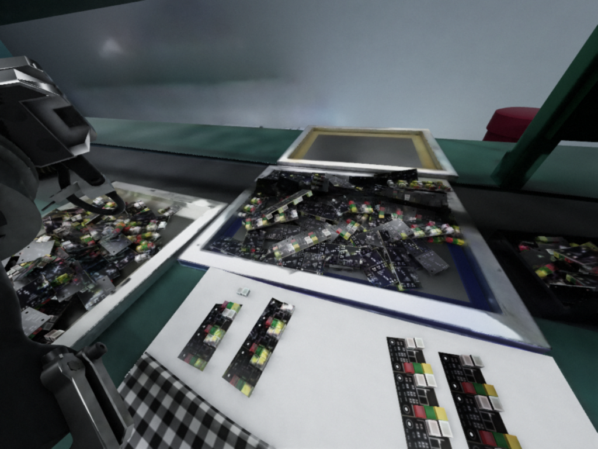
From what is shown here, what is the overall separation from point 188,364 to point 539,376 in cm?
39.3

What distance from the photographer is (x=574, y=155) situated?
0.61m

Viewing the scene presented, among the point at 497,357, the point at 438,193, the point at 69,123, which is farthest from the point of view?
the point at 438,193

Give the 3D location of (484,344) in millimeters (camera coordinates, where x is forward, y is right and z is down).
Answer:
(231, 224, 145)

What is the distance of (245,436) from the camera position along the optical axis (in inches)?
6.97

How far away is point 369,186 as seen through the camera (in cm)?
50.3

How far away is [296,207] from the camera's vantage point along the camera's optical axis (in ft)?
1.30

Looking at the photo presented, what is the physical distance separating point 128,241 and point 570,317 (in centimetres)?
70.3

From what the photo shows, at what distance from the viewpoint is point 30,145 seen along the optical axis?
10.2 cm

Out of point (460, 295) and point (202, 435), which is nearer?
point (202, 435)

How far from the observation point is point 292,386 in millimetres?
209

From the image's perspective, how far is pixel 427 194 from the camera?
1.349ft

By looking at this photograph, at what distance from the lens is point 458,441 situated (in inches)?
6.90

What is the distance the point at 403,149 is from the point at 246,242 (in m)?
0.66

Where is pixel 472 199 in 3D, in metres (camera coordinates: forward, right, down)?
(0.475, 0.432, -0.062)

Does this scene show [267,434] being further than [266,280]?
No

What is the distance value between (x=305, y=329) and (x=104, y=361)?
0.839 feet
